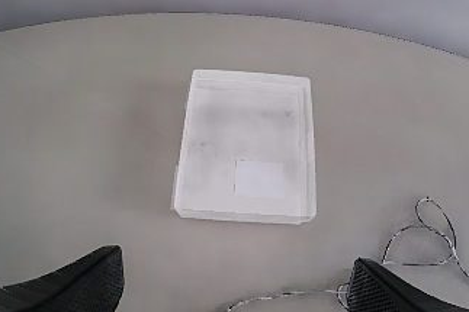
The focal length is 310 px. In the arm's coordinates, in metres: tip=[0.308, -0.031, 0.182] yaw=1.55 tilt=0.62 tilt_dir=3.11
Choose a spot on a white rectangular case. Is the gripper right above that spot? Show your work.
White rectangular case: at (238, 132)
Where the gripper would land: (232, 276)
Offset right in the picture ≈ -0.002 m
Offset up in the picture ≈ 0.092 m
Picture right, in the arm's axes = (cos(yaw), sin(yaw)) = (cos(1.55), sin(1.55)) = (0.021, 1.000)
Picture up, in the arm's axes = (-sin(yaw), cos(yaw)) = (-1.000, 0.021)
Move = offset right × picture right + offset up × picture up = -0.002 × (0.021, 1.000) + 0.092 × (-1.000, 0.021) = (-0.092, 0.000) m
New position = tip + move = (0.308, -0.031) + (-0.092, 0.000) = (0.216, -0.031) m
Distance to move = √((-0.092)² + 0.000²) = 0.092 m
Lined up (within 0.02 m)? 0.092 ≥ 0.02, so no
